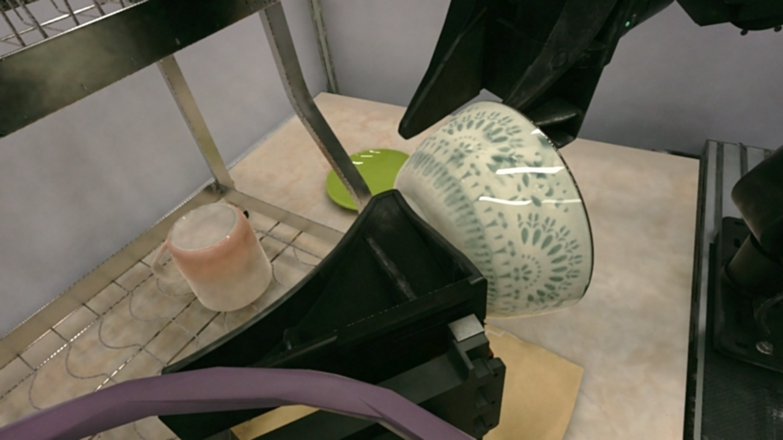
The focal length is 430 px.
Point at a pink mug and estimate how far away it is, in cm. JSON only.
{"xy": [229, 259], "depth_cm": 42.9}
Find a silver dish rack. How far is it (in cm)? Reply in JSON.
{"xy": [46, 67], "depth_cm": 20.0}
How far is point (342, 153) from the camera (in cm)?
43.0
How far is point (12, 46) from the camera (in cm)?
49.2
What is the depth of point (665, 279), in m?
0.50
